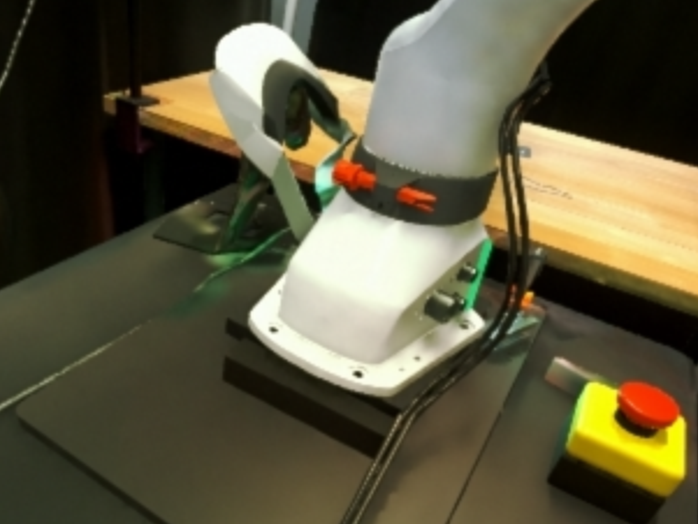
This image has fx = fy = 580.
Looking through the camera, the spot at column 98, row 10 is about 101 centimetres away.
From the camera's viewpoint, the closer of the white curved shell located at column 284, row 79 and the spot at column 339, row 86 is the white curved shell located at column 284, row 79.
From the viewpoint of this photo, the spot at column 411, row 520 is 39 centimetres away.
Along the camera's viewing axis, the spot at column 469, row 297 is 54 centimetres out.
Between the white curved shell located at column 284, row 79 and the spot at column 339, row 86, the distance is 80 centimetres.
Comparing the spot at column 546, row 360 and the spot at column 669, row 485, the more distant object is the spot at column 546, row 360.
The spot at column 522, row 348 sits 60 centimetres from the camera.
